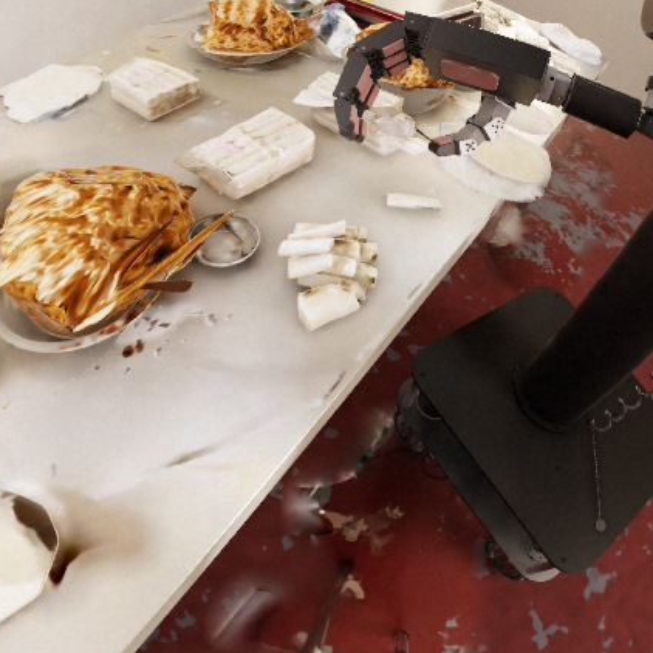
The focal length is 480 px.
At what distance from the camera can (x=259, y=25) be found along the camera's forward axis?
31.25 inches

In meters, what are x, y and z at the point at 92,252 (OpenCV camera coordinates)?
(-0.217, -0.069, 0.403)

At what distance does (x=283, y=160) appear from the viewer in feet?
2.019

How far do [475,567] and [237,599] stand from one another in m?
0.632

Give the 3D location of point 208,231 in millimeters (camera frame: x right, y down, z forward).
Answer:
(-108, -87, 421)

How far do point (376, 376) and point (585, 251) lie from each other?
121.2 centimetres

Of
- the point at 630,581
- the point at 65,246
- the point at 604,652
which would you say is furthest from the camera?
the point at 630,581

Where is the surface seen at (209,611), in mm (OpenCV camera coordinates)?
(-299, 697, 1008)

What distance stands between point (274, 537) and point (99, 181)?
0.980 meters

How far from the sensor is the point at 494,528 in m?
0.946

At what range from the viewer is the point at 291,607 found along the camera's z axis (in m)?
1.037

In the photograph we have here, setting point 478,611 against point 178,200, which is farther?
point 478,611

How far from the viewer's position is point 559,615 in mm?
1046

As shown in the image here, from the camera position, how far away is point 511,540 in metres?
0.931

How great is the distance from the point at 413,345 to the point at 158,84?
110.0cm

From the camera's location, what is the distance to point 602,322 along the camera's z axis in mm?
708

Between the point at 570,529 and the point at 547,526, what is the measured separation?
0.184 feet

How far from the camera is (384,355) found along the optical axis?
1.487 m

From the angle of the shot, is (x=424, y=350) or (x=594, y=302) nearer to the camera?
(x=594, y=302)

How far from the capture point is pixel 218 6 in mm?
773

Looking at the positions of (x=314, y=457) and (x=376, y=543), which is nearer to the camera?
(x=376, y=543)

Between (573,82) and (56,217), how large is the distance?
0.565 metres

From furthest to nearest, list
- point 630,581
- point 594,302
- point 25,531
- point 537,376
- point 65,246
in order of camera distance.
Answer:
point 630,581, point 537,376, point 594,302, point 65,246, point 25,531
